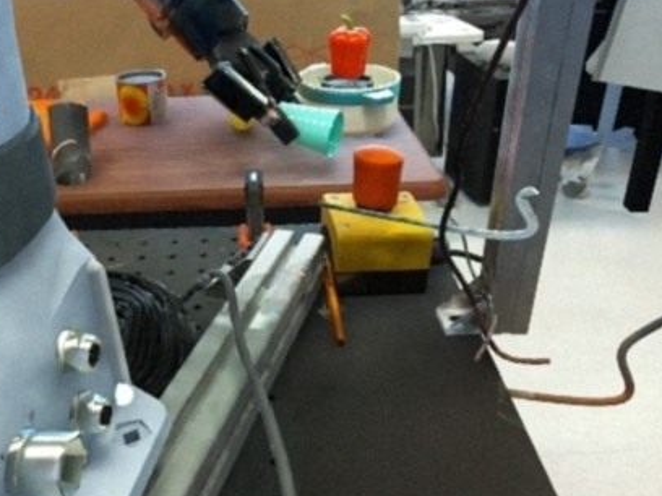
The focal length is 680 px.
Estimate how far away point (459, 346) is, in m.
0.47
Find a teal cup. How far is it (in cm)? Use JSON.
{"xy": [326, 127], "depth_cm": 68.3}
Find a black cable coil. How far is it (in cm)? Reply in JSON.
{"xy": [138, 324], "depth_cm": 41.0}
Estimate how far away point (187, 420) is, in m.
0.35
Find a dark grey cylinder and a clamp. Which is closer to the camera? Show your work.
Dark grey cylinder: at (65, 171), depth ≈ 71.7 cm
Clamp: at (255, 213), depth ≈ 57.7 cm
Depths: 57.7 < 71.7
Closer: clamp
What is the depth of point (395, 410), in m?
0.42
